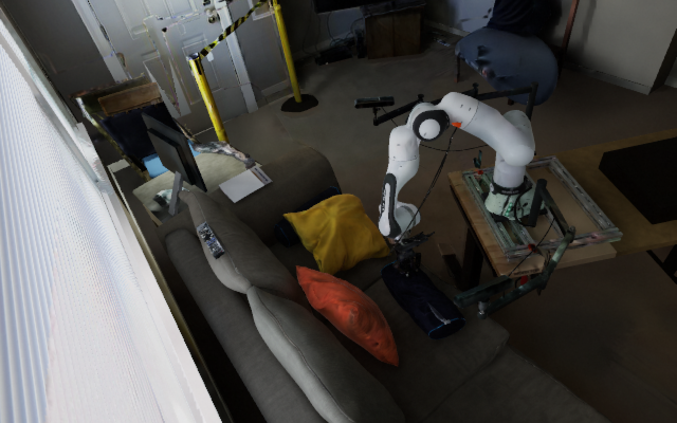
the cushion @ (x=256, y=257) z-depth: 164 cm
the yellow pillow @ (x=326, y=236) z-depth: 194 cm
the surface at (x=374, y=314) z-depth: 153 cm
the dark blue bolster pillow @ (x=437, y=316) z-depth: 163 cm
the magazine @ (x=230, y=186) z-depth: 215 cm
